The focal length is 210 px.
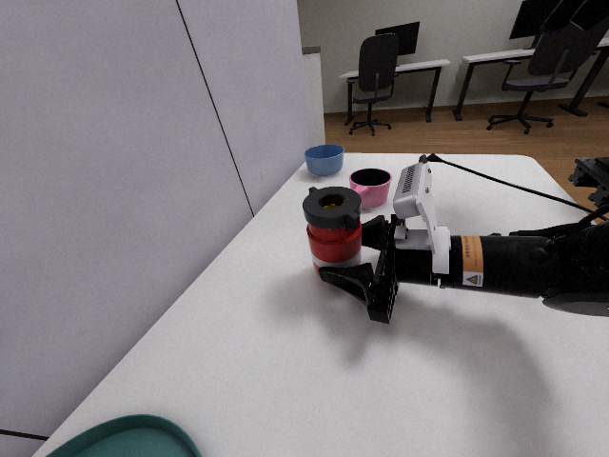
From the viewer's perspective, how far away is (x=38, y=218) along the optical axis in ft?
0.632

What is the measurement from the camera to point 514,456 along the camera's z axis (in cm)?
16.5

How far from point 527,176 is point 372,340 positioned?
0.527 m

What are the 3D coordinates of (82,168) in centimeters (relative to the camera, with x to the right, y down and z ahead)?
(-22.9, -6.1, 21.5)

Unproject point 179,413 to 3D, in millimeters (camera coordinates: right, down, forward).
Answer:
(-129, 191, 215)

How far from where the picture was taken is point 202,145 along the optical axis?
34.1 centimetres

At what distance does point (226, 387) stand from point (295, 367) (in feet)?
0.251

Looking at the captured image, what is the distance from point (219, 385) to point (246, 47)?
548 mm

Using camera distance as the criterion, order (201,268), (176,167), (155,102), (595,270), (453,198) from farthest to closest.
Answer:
(453,198) → (201,268) → (176,167) → (155,102) → (595,270)

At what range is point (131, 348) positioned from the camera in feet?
0.901

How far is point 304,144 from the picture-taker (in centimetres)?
70.2

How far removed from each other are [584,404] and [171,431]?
0.375 metres

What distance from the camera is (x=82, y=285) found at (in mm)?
228

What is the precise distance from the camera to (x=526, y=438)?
0.563ft

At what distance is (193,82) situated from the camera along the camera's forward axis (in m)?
0.312

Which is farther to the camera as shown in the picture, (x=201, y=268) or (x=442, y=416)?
(x=201, y=268)

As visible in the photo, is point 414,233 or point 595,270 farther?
point 414,233
